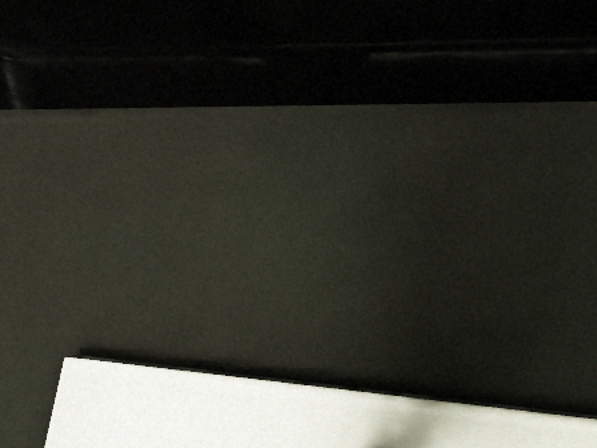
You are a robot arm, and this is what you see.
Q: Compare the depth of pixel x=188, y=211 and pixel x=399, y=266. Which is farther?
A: Pixel x=188, y=211 is the farther one.
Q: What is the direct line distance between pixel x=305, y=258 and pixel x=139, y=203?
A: About 9.6 centimetres, straight-line.
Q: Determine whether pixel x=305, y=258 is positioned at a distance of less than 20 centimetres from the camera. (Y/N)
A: Y.
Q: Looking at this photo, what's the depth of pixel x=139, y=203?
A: 19.9 centimetres or so.
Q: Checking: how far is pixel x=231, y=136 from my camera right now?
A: 19.5 centimetres from the camera.
